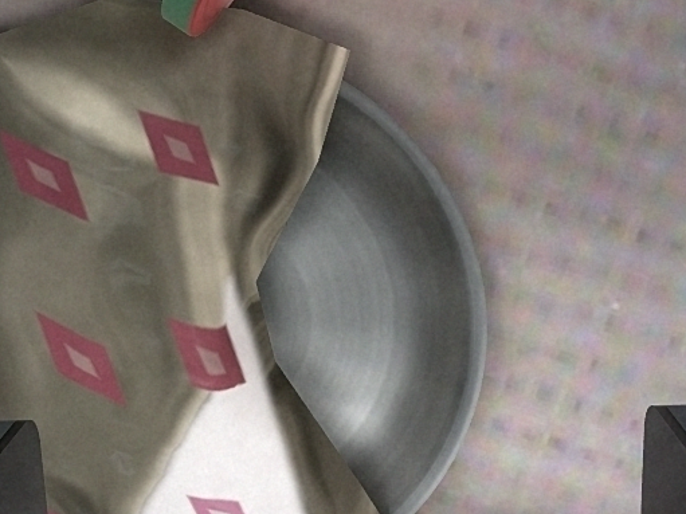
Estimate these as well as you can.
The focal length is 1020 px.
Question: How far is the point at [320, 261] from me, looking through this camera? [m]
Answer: 0.252 m

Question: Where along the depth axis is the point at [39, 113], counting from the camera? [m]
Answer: 0.210 m

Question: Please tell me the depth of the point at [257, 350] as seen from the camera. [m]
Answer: 0.230 m

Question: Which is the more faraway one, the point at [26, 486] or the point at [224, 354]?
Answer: the point at [224, 354]

